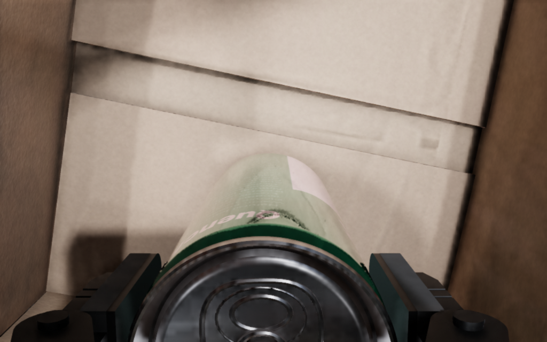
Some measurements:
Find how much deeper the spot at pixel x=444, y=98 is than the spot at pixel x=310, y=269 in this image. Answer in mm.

127 millimeters farther.

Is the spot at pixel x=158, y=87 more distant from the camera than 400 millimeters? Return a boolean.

false

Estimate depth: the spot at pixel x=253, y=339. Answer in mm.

It's roughly 99 millimeters from the lens.

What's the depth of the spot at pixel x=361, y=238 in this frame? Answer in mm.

The camera is 233 millimeters from the spot at pixel x=361, y=238.

